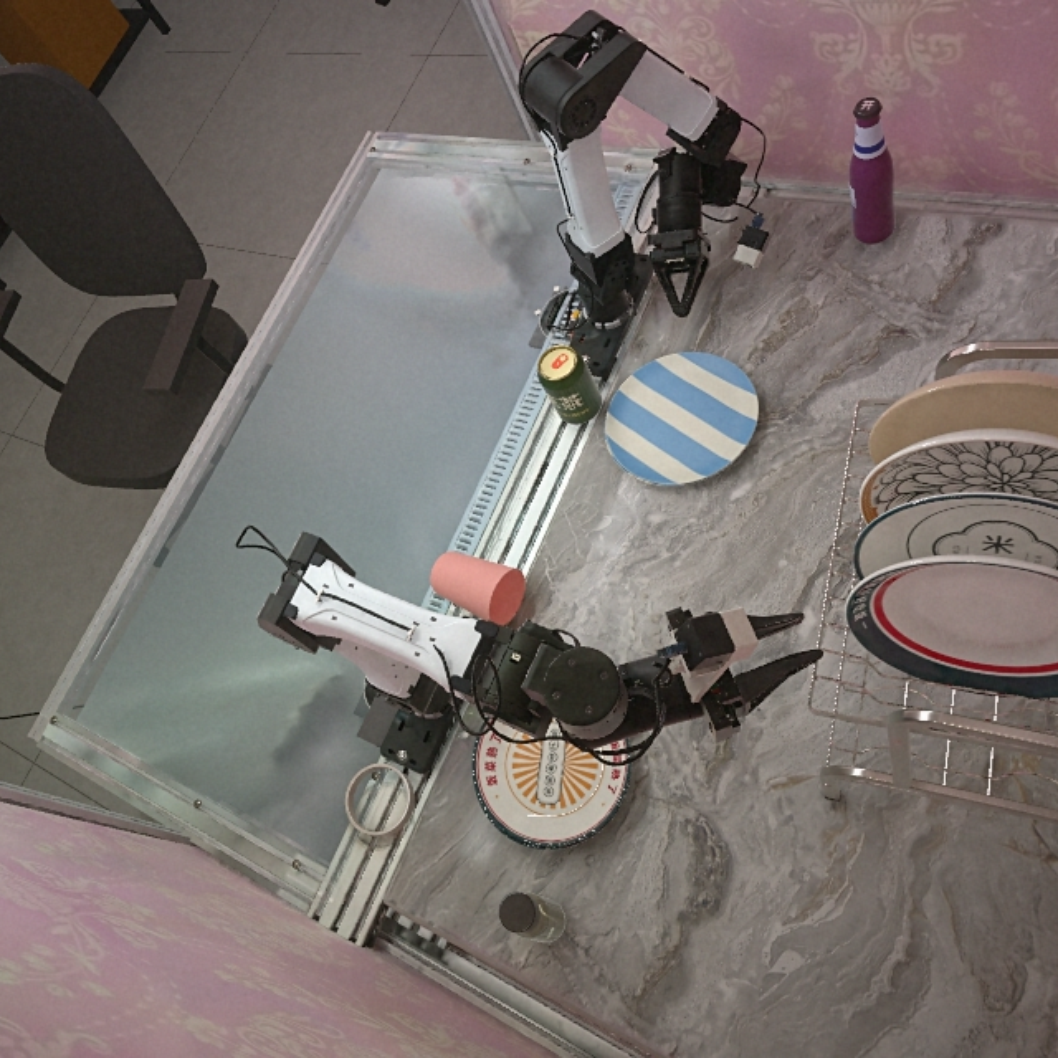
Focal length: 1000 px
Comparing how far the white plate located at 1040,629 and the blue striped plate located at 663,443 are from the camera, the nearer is the white plate.
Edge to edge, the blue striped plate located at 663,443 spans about 0.20 m.
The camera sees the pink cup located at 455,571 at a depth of 1.32 m.
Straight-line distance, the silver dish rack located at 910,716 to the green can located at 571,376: 0.70 m.
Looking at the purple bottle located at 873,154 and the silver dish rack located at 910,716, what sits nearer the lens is the silver dish rack.
